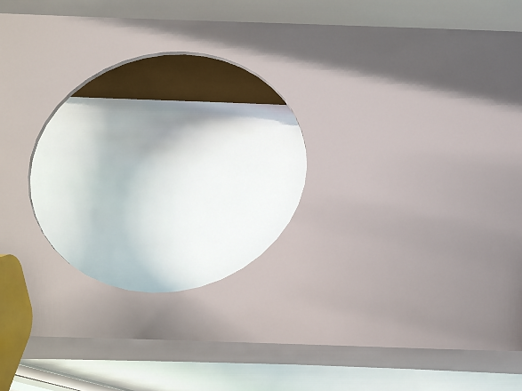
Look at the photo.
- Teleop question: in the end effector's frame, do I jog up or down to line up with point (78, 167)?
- down
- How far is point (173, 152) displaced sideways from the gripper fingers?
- 3.2 cm left
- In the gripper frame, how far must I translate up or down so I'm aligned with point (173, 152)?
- 1.3 cm down
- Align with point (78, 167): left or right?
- left
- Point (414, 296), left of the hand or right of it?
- right
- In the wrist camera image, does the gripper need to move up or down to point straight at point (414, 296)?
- down
